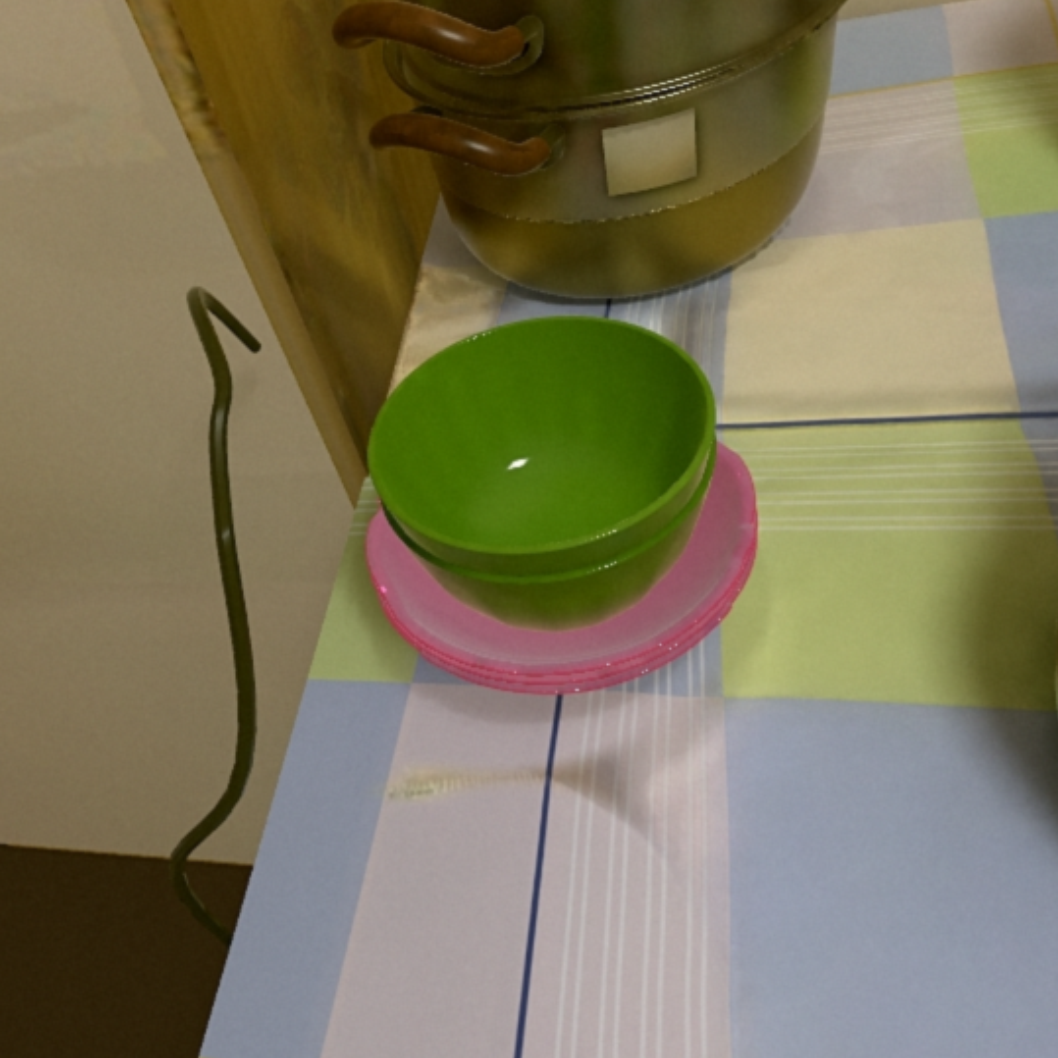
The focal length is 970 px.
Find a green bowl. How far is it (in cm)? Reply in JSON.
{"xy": [515, 407], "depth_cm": 49.0}
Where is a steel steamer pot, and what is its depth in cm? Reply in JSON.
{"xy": [737, 128], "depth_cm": 53.3}
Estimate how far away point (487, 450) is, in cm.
49.3
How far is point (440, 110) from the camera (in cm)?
57.3
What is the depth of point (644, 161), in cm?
53.5
